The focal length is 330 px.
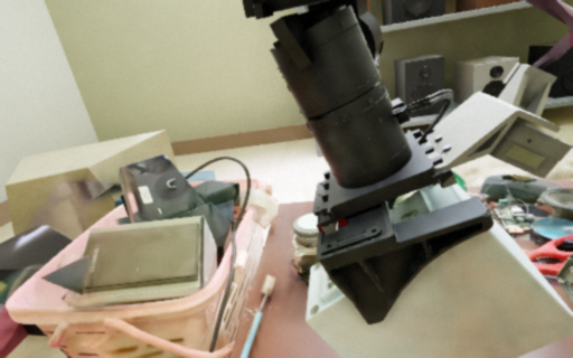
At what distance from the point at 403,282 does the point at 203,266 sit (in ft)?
1.038

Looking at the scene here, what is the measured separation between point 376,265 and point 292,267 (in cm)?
36.6

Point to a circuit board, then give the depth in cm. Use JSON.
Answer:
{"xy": [505, 212], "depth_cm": 60.4}

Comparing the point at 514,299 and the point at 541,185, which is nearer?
the point at 514,299

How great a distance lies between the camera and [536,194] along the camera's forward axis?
2.044 ft

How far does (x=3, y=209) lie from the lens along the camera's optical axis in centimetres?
154.8

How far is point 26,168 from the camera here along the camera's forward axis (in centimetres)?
110.3

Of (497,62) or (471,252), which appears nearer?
(471,252)

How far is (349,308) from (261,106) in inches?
74.34

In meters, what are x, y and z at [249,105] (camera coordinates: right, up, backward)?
(-0.236, 0.462, -2.050)

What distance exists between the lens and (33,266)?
0.721 meters

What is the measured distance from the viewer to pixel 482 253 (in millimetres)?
211

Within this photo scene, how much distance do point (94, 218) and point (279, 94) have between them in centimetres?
128.4

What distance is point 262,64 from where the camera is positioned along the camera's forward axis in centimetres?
194.6

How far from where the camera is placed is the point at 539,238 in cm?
53.4

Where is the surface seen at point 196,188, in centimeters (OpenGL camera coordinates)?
(-18.5, -2.0, -66.8)

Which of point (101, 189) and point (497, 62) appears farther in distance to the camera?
point (497, 62)

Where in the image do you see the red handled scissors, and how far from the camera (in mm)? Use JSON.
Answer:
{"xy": [544, 251], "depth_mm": 483}

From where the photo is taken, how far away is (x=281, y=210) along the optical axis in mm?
776
